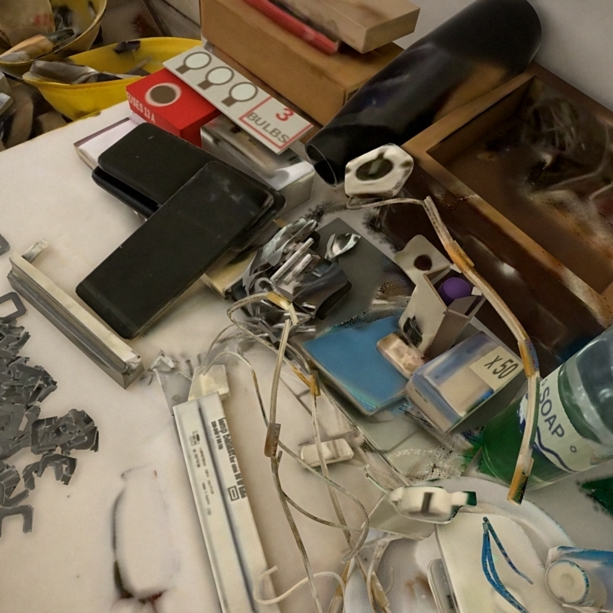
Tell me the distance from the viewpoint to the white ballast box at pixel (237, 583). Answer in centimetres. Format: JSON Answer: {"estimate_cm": 33.6}
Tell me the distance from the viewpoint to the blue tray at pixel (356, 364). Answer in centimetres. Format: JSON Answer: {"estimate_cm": 41.8}
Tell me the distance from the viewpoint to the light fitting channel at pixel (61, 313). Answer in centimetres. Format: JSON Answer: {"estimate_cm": 42.7}
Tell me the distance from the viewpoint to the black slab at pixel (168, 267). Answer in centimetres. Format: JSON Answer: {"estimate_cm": 44.4}
